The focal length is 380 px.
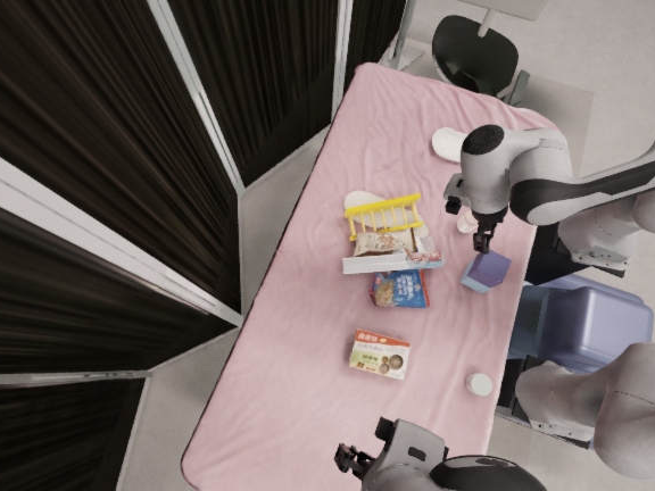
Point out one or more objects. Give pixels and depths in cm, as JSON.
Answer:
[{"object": "plastic wrap roll", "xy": [419, 258], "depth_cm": 108.3}, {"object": "purple cube", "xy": [486, 273], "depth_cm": 99.4}, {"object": "blue snack bag", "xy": [409, 293], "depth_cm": 108.9}, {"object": "yellow toy rack", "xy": [358, 209], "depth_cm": 109.6}]

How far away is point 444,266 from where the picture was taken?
1.14 meters

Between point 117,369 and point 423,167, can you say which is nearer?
point 423,167

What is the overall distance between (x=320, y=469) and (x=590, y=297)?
889 millimetres

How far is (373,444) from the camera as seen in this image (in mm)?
994

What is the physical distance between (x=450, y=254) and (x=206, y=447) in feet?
2.84

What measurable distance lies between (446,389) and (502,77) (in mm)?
1371

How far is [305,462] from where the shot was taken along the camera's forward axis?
3.207ft

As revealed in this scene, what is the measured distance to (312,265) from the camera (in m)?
1.13

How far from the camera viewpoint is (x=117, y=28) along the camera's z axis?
736 millimetres

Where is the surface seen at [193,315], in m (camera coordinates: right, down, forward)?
(-0.427, 0.223, 1.209)

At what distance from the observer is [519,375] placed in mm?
1058

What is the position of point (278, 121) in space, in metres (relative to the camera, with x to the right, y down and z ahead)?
(-0.221, -0.556, 1.693)

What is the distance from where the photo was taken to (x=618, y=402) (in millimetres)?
710

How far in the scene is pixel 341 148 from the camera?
4.117 ft

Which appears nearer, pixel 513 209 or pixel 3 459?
pixel 513 209

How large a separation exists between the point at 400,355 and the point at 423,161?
2.040 ft

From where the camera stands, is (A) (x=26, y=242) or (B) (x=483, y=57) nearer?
(A) (x=26, y=242)
